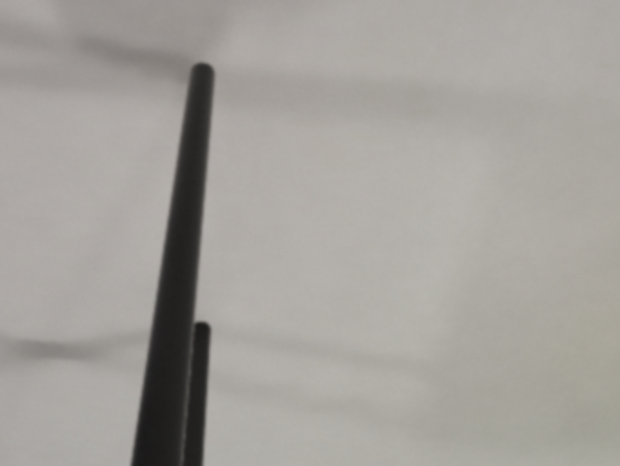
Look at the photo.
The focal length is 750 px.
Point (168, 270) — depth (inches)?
Around 16.1 inches.
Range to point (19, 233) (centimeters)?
About 72.3 centimeters from the camera.
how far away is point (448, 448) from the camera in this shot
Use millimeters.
968 millimeters.
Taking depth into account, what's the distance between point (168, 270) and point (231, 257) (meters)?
They're about 0.349 meters apart.
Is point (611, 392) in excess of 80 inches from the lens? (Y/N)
N
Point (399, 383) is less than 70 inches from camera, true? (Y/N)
Y
